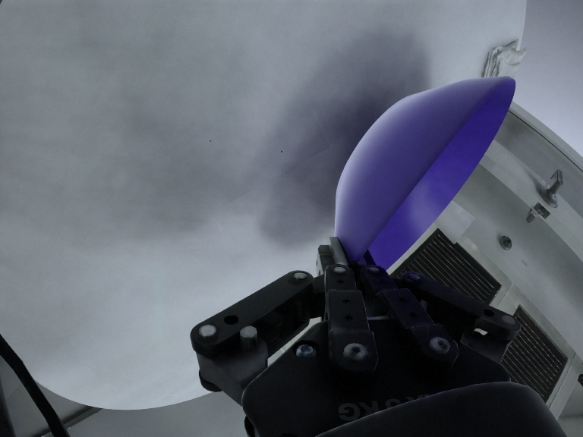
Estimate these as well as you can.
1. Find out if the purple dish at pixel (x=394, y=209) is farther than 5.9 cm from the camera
Yes
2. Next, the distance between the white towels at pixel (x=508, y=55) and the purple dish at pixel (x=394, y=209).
The distance of the white towels at pixel (x=508, y=55) from the purple dish at pixel (x=394, y=209) is about 39.1 cm.
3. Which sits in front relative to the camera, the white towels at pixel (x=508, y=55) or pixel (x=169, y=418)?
Comparing the white towels at pixel (x=508, y=55) and pixel (x=169, y=418), the smaller distance from the camera belongs to the white towels at pixel (x=508, y=55).
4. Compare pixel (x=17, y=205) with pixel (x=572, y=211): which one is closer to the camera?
Of pixel (x=17, y=205) and pixel (x=572, y=211), the camera is closer to pixel (x=17, y=205).
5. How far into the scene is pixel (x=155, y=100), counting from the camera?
The z-distance from the camera to pixel (x=155, y=100) is 9.8 cm.
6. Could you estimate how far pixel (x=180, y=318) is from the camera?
The distance between the lens and pixel (x=180, y=318) is 22.3 cm.
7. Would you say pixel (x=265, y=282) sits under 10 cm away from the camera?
No
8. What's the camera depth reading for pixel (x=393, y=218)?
From the viewpoint of this photo, pixel (x=393, y=218) is 26.9 cm away.
